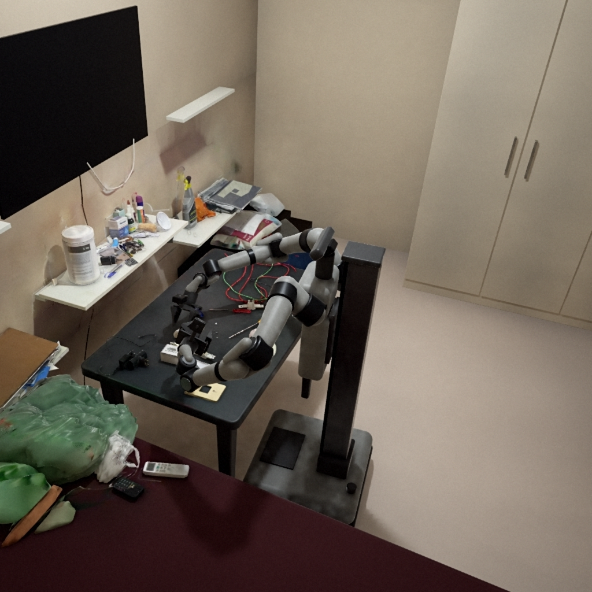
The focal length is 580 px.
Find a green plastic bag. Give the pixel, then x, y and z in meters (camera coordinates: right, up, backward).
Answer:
(70,451), at (-0.695, -0.481, -1.793)

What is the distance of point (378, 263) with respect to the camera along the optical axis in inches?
71.81

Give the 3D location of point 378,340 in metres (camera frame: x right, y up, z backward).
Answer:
(0.494, -0.265, -3.481)

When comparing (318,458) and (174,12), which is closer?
(318,458)

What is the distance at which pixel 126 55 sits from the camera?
2539mm

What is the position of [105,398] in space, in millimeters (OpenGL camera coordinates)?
(-723, -390, -2205)

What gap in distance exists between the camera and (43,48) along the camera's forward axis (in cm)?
206.1

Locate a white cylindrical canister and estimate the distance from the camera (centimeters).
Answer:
[85, 269], 235.4 centimeters

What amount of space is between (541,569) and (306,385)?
1309 millimetres

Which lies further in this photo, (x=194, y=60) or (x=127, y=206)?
(x=194, y=60)

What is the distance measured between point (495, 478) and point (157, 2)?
106.53 inches

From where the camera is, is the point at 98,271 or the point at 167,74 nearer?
the point at 98,271

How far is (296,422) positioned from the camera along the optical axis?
8.620 ft

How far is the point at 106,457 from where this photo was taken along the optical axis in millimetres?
1862

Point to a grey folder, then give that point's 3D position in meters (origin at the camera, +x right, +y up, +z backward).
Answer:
(230, 193), at (-0.399, 0.630, -3.568)

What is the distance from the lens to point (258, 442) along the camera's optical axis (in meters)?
2.778

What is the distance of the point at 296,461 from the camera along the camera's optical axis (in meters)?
2.449

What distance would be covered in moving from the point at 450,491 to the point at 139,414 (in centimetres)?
152.4

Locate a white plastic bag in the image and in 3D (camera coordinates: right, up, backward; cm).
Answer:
(115, 454), at (-57.9, -50.7, -186.1)

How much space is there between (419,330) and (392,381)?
528mm

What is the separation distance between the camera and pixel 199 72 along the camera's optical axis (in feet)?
10.611
